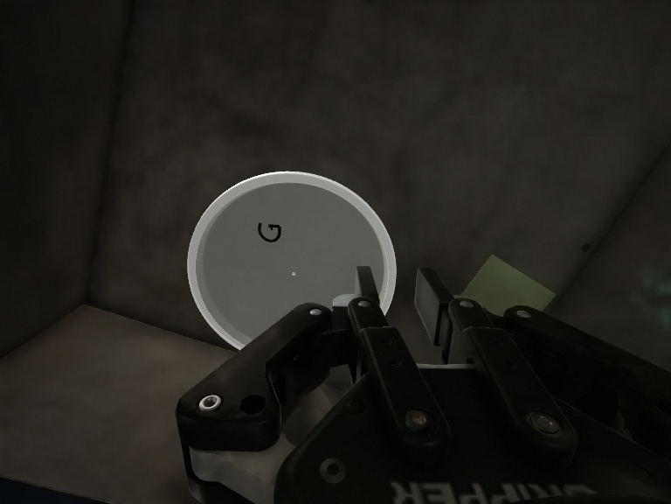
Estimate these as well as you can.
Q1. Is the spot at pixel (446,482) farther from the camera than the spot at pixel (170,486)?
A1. Nope.

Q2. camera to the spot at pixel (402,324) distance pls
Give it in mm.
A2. 203 millimetres.

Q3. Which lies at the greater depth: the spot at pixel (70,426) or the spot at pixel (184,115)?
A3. The spot at pixel (184,115).

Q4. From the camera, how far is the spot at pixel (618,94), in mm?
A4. 161 millimetres.

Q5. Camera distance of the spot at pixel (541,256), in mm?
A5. 189 millimetres.

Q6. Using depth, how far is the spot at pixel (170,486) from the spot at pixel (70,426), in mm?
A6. 49 millimetres.

